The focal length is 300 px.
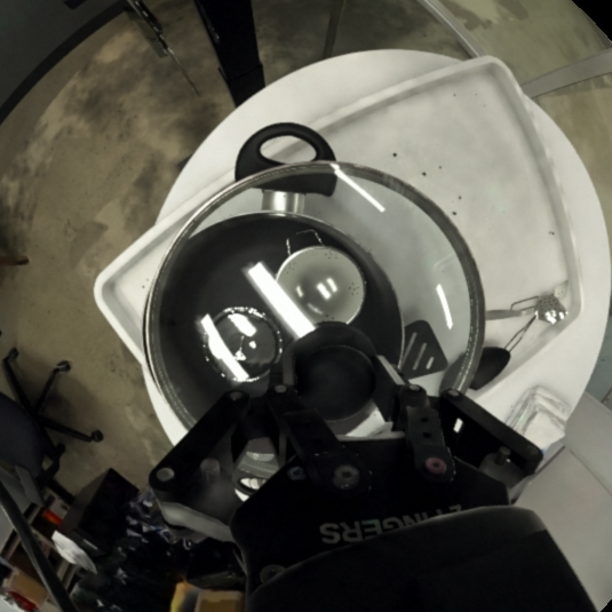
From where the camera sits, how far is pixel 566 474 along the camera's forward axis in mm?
652

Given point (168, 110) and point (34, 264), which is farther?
point (34, 264)

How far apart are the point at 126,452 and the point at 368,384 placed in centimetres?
163.1

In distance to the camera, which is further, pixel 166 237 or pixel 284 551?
pixel 166 237

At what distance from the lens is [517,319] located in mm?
384

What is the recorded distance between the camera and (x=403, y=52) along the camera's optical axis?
276 mm

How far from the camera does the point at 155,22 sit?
0.163 m

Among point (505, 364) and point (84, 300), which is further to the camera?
point (84, 300)

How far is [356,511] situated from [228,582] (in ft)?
3.924

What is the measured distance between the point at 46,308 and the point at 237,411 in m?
1.462

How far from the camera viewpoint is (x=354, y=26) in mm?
802

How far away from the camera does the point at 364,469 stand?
0.224 feet

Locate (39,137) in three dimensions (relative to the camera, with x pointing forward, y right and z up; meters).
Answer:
(0.777, -1.150, 0.776)

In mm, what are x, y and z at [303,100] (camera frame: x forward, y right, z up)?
(291, 2, 242)

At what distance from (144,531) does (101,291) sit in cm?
155.2

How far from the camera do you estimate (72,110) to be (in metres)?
0.774

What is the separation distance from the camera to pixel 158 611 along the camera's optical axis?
0.717 metres
